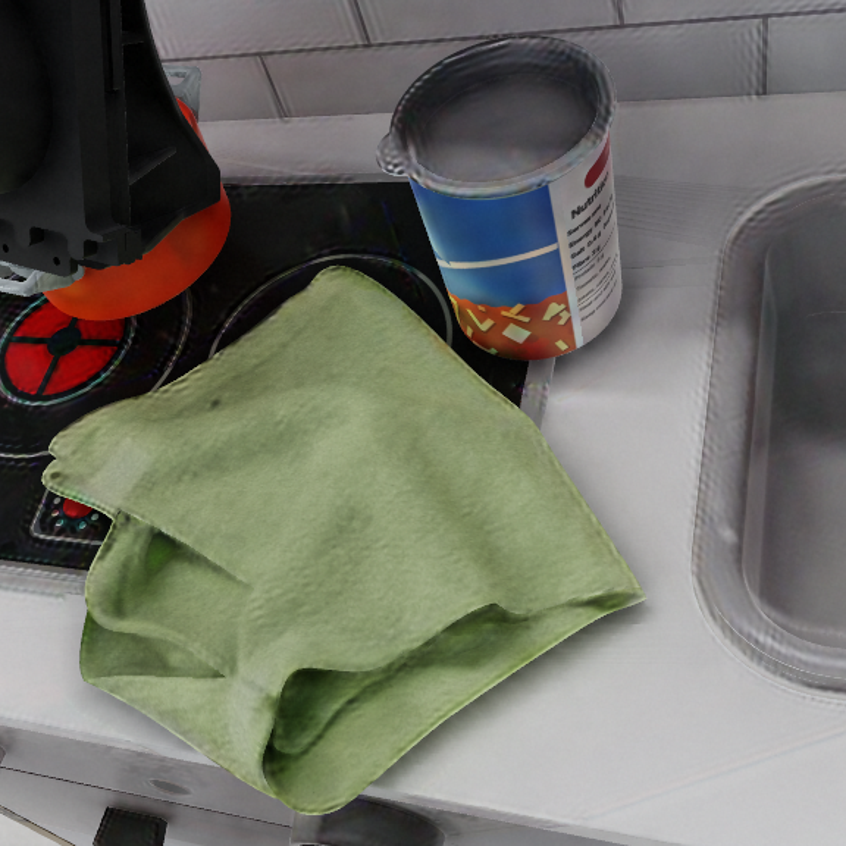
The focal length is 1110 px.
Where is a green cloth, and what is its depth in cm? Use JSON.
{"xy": [254, 580], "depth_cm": 32.6}
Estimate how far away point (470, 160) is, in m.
0.32
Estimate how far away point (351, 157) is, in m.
0.46
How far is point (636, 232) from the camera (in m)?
0.40
